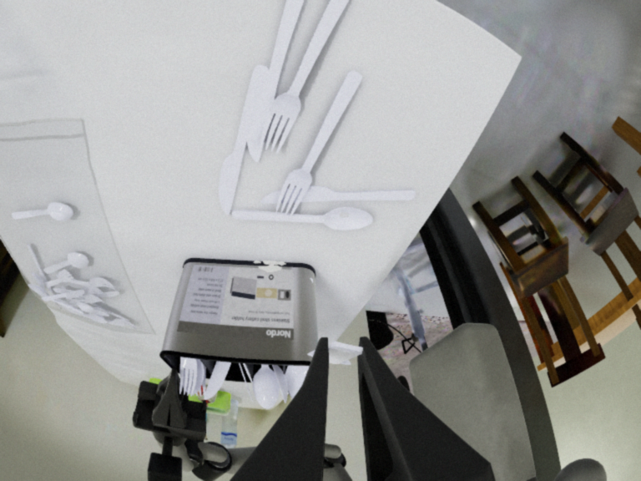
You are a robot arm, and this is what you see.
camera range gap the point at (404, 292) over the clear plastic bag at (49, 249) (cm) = 101.7
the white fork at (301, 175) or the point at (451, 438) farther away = white fork at (301, 175)
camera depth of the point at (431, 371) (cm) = 40.6
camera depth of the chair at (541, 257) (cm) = 87.5
